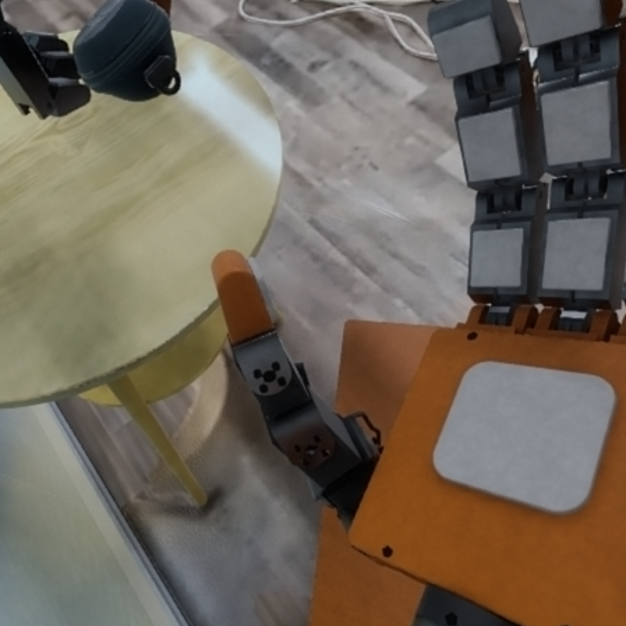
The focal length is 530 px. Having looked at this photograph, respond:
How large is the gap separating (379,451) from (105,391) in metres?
0.697

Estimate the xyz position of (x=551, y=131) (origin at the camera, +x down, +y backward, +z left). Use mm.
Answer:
(-82, -266, -107)

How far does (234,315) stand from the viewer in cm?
21.6

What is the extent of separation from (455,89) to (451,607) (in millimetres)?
239

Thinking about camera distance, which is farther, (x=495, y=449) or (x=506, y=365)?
(x=506, y=365)

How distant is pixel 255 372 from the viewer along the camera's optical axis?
22.2 centimetres

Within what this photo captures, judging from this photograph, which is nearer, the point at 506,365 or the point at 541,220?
the point at 506,365

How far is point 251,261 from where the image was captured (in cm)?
22.6

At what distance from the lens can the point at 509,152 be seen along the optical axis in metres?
0.281

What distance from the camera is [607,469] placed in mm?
218

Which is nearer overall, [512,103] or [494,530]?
[494,530]

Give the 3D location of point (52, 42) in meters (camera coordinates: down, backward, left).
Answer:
(-0.240, -0.465, 0.234)

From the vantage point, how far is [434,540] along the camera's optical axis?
0.232 m

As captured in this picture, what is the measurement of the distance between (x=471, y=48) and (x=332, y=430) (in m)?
0.184

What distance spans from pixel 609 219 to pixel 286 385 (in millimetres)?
168

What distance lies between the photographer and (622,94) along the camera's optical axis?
0.253 metres

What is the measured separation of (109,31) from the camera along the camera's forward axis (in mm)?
334
